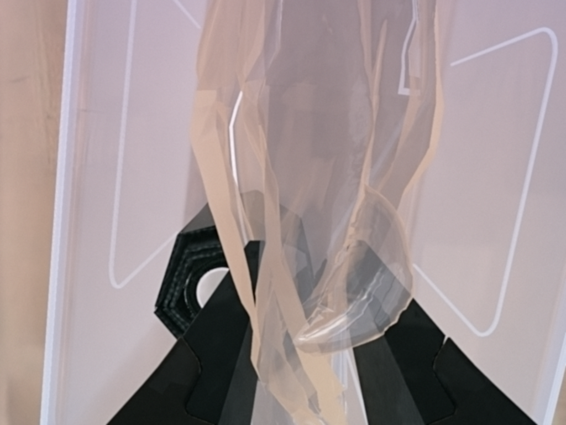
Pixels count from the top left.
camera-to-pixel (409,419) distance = 7.6cm
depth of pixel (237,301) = 9.4cm
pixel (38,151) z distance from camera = 31.8cm
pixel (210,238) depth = 23.7cm
